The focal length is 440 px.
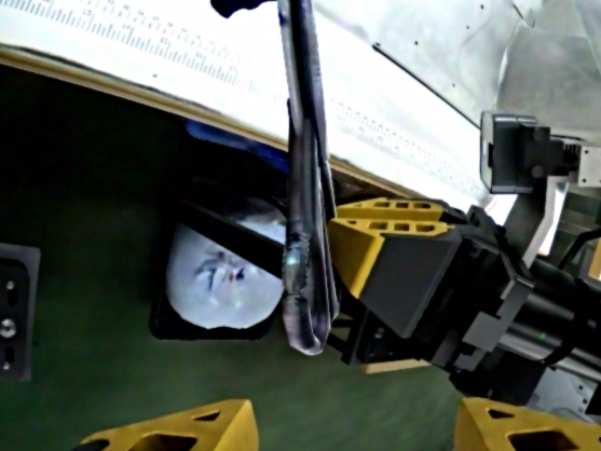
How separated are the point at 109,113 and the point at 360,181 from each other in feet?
2.549

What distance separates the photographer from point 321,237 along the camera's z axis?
0.640ft

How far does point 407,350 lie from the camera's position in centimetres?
45.6

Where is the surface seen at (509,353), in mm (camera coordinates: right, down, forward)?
(189, 116, 355)

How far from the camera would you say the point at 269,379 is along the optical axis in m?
1.458

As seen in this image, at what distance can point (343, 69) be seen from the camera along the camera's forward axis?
344mm

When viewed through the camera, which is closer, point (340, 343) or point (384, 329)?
point (384, 329)

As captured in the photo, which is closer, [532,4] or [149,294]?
[532,4]

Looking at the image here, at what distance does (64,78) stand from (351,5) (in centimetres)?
22.4

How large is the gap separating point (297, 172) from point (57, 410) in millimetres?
1157

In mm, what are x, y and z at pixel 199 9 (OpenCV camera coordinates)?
(-69, -139, 258)

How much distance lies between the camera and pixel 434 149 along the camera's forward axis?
44.4 centimetres

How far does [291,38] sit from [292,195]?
6.9 centimetres

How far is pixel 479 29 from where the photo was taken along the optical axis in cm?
44.4

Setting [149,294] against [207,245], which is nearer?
[207,245]

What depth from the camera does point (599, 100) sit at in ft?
1.260

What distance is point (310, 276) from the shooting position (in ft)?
0.637

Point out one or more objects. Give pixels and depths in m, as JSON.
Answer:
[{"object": "black scissors", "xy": [299, 254], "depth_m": 0.173}]
